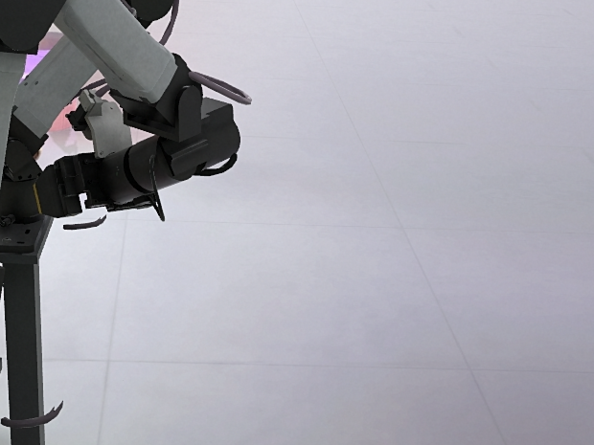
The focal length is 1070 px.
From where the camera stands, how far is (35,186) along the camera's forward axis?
1.196 metres

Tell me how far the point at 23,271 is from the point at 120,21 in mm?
521

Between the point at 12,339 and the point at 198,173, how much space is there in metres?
0.433

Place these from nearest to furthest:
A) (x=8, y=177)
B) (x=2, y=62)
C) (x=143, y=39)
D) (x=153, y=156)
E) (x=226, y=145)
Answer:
(x=2, y=62)
(x=143, y=39)
(x=153, y=156)
(x=226, y=145)
(x=8, y=177)

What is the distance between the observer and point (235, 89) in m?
1.201

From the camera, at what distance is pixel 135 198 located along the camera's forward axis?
1.176 metres

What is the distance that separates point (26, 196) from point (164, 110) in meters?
0.367

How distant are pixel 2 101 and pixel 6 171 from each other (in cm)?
44.1

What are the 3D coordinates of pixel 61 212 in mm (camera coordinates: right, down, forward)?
(-261, -11, 1174)

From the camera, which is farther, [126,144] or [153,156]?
[126,144]

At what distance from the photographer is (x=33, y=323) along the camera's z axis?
4.710ft

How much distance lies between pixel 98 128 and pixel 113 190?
0.075 meters

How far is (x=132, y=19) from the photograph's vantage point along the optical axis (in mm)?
1009

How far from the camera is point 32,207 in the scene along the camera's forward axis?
1.368 meters

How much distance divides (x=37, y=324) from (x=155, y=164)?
1.476 ft

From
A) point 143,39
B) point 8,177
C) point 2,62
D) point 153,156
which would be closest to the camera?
point 2,62

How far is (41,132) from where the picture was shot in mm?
1338

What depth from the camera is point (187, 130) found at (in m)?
1.100

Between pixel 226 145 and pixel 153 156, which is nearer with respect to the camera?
pixel 153 156

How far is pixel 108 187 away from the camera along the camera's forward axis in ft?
3.836

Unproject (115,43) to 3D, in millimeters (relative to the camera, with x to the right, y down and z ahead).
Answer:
(-171, -168, 998)

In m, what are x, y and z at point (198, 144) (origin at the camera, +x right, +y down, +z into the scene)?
(-0.105, -0.083, 1.139)

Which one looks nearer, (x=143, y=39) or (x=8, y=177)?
(x=143, y=39)
